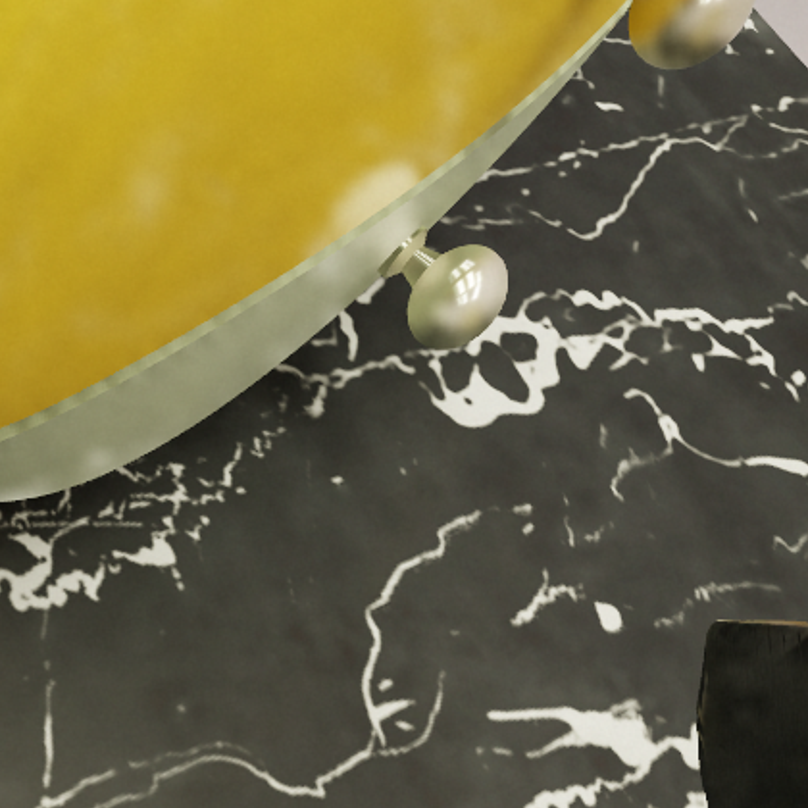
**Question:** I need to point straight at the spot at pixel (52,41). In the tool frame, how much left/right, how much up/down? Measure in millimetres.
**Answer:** It's 22mm left and 26mm up in the gripper's frame.

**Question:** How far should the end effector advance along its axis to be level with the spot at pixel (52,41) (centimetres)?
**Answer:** Estimated 3.6cm.

